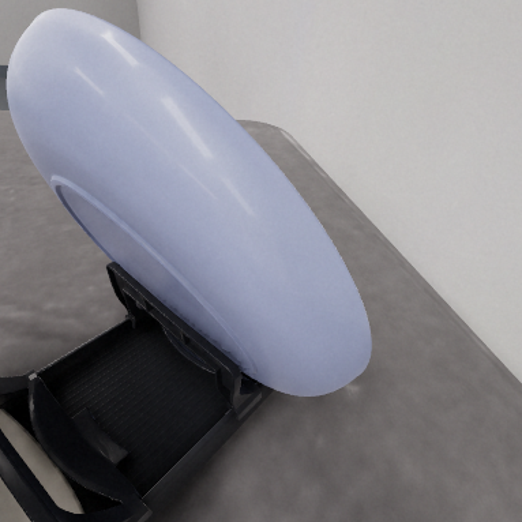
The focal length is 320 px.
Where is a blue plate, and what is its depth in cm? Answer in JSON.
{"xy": [130, 153], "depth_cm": 7.6}
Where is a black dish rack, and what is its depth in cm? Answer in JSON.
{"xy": [166, 428], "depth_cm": 19.1}
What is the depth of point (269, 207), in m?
0.076
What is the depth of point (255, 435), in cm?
20.6
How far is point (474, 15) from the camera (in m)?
0.274
